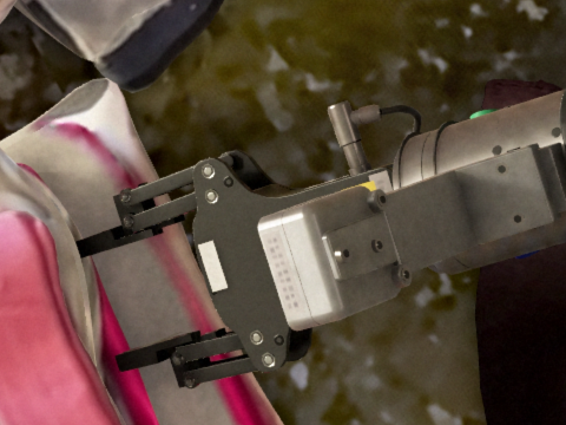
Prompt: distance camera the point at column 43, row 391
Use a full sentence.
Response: The camera is separated from the point at column 43, row 391 by 1.38 meters.

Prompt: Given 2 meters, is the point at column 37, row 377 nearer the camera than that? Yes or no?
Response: Yes

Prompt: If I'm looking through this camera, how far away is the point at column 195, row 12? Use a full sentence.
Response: The depth of the point at column 195, row 12 is 1.48 meters.

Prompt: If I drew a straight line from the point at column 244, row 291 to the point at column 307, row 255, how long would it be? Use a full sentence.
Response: A string stretched from the point at column 244, row 291 to the point at column 307, row 255 would measure 0.17 meters.

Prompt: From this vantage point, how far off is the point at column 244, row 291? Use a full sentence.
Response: From the viewpoint of this photo, the point at column 244, row 291 is 1.38 meters away.

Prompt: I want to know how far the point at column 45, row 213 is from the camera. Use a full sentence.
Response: From the lens, the point at column 45, row 213 is about 1.39 meters away.

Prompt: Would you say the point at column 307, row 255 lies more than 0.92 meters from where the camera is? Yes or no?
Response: Yes

